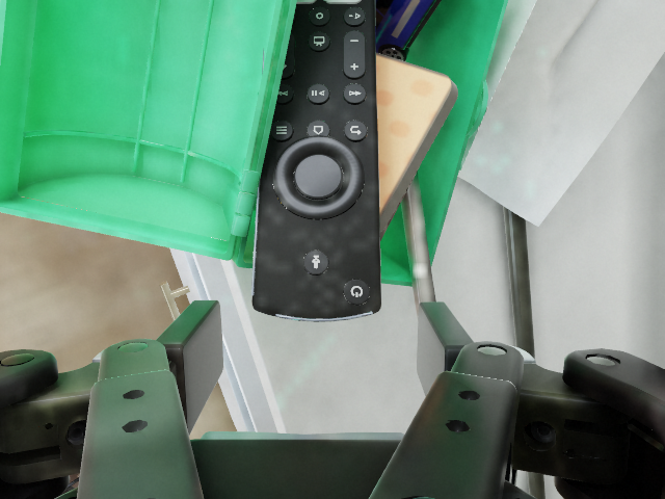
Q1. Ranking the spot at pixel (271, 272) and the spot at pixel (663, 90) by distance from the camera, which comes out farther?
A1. It would be the spot at pixel (663, 90).

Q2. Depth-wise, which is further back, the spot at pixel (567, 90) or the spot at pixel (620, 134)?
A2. The spot at pixel (620, 134) is deeper.

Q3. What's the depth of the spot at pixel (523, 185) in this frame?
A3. 26.6 cm.

